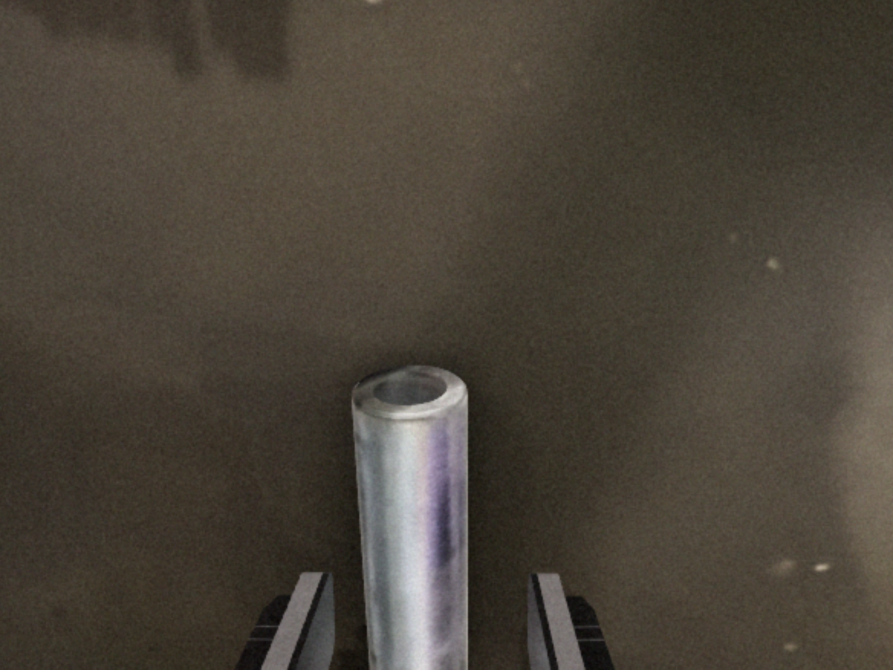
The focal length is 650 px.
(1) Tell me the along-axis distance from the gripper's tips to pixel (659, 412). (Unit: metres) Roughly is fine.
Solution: 0.04 metres.
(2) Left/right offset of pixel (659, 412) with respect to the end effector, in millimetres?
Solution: 66 millimetres to the right.
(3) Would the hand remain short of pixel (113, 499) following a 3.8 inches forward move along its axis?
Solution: Nope.
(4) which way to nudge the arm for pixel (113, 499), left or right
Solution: Left.
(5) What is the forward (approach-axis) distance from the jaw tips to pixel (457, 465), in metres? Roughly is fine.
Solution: 0.02 metres.
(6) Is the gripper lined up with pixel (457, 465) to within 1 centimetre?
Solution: Nope.
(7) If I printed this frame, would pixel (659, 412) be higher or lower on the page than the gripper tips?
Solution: Higher.
